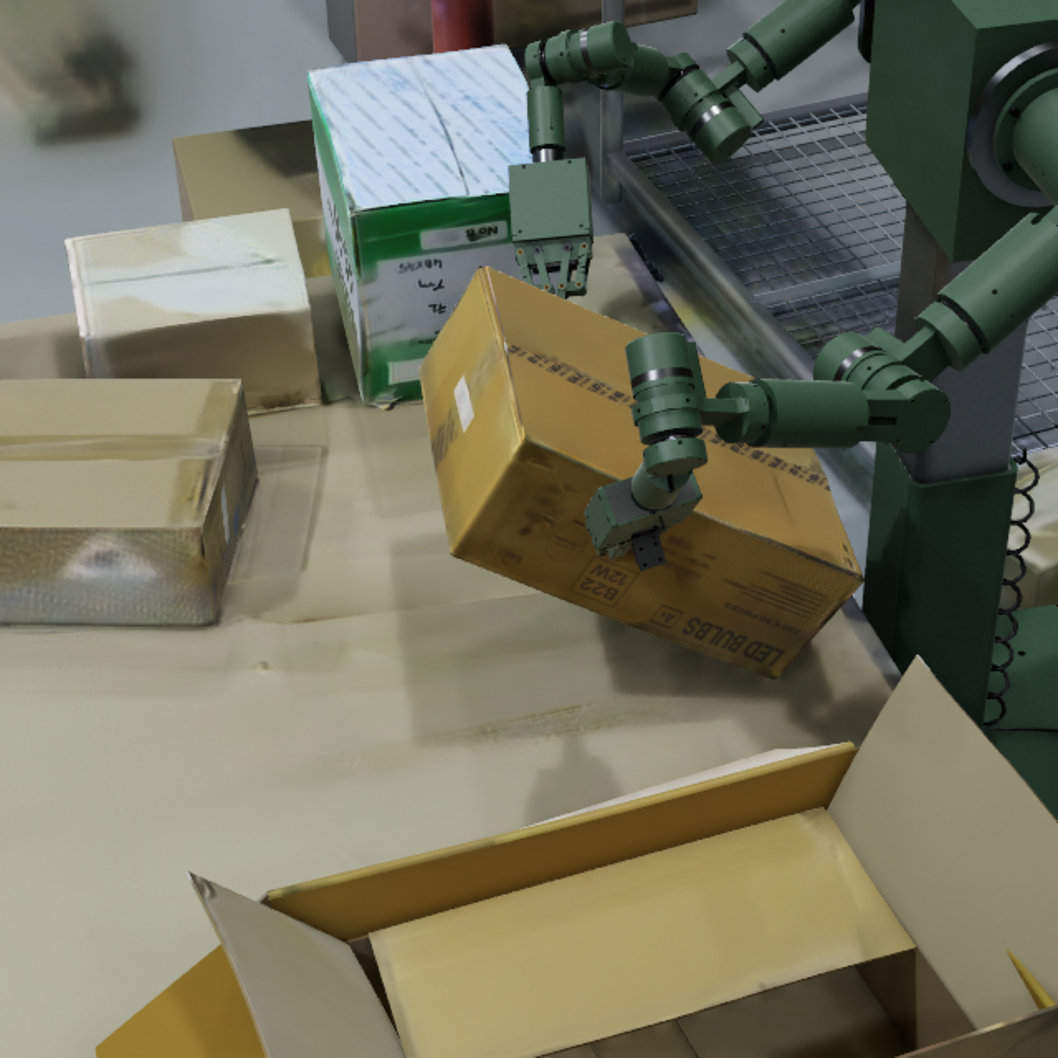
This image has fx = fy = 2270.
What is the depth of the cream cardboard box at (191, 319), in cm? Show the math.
Real size ≈ 29.3 cm
Edges: (79, 335), (310, 304)
Apparent size = √((310 - 79)² + (335 - 304)²) = 233 px
Depth = focal length × real size / apparent size = 2270 × 29.3 / 233 = 285.5 cm
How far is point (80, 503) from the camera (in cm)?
259.9
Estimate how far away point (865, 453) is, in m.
4.225
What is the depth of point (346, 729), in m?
2.503
